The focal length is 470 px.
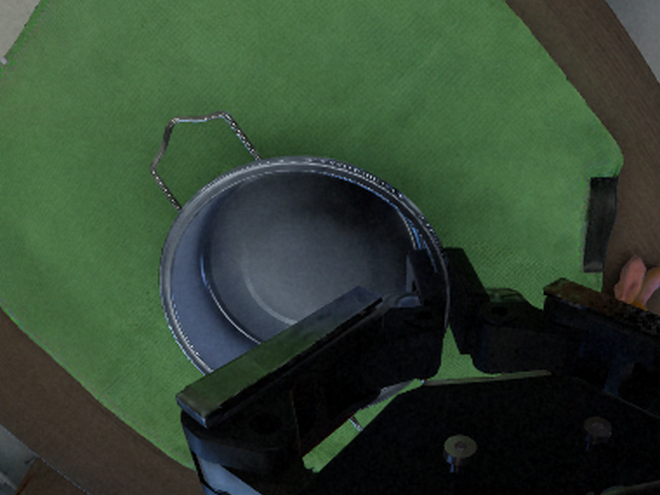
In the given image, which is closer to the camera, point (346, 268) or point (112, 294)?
point (346, 268)

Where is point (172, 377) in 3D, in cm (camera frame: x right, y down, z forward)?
(-8.4, 7.1, 23.8)

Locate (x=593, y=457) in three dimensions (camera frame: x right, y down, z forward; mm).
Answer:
(46, 39, 70)

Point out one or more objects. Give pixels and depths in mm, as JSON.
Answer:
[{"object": "orange plush toy", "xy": [634, 287], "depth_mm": 206}]

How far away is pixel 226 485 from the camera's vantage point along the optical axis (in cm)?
8.5

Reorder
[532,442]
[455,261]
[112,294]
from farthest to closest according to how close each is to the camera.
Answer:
[112,294] > [455,261] > [532,442]

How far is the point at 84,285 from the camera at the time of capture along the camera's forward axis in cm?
22.0

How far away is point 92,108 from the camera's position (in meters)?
0.186

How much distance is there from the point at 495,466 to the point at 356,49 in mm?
157

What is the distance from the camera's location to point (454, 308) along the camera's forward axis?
0.149 m

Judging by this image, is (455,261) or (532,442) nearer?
(532,442)

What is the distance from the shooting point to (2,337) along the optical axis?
0.789ft

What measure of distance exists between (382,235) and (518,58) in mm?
94

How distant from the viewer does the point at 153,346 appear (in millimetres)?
232

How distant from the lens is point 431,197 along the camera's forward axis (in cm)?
19.9

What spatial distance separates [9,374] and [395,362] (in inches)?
10.46

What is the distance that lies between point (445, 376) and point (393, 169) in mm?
113

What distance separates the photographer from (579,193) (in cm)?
19.6
